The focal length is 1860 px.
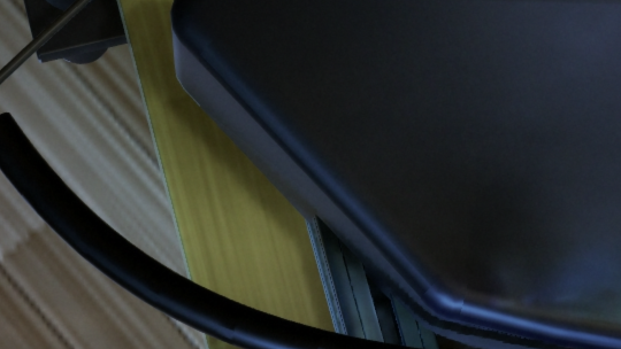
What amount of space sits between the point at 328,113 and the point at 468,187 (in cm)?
6.7

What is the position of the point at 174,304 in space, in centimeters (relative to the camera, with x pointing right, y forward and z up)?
(-5.8, 79.4, -5.6)

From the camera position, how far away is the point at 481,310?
767 mm

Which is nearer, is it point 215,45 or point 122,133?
point 215,45

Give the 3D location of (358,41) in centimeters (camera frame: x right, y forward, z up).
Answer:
(2.0, 79.3, 5.7)

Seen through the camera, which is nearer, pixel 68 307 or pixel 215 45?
pixel 215 45

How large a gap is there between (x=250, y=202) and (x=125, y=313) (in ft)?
2.529

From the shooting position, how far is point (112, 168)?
1654 millimetres

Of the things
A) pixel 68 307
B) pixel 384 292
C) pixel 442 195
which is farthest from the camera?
pixel 68 307

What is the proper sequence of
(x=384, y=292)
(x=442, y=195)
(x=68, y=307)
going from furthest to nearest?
(x=68, y=307) > (x=384, y=292) > (x=442, y=195)

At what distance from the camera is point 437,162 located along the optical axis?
2.562 feet

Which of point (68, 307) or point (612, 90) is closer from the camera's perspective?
point (612, 90)

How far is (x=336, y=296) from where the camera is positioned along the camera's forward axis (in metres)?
0.825

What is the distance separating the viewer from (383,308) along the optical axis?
830 millimetres

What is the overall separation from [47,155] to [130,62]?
0.114 m

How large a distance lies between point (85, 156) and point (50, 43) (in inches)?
29.50

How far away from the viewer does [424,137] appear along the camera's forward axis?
2.571 feet

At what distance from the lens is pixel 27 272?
5.326 ft

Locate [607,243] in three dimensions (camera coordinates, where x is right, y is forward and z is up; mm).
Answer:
(124, 775, -29)

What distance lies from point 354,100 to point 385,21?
0.126 ft

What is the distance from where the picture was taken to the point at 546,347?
2.578ft

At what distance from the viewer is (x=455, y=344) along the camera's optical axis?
0.833 meters

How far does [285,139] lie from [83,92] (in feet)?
2.988
